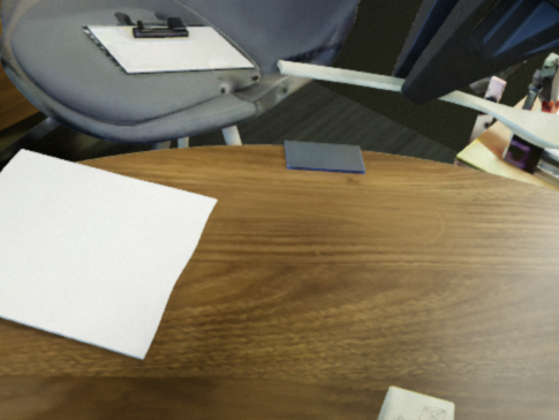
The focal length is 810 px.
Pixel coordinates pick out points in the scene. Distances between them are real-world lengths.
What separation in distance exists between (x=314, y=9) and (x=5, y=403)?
144.1 cm

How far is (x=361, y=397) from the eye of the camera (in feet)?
1.235

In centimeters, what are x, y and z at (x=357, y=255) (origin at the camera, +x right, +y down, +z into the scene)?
(4.4, 2.5, 44.9)

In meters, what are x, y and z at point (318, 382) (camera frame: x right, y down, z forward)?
(0.018, 0.081, 0.379)

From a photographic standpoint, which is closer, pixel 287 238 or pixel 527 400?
pixel 527 400

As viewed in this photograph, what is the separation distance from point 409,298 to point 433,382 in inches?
2.14

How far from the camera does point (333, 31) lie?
162.5 cm

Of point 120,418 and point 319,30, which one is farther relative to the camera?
point 319,30

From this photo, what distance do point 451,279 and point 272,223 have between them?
0.104m

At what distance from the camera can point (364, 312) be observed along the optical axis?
41.7cm

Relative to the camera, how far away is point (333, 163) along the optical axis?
50.6cm

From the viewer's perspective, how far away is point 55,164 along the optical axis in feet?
1.537

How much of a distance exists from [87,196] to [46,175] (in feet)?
0.095

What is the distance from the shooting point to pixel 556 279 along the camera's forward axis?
1.496ft

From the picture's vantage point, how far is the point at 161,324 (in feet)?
1.288

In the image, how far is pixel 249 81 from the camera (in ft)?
5.532

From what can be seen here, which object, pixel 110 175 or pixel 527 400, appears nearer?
pixel 527 400
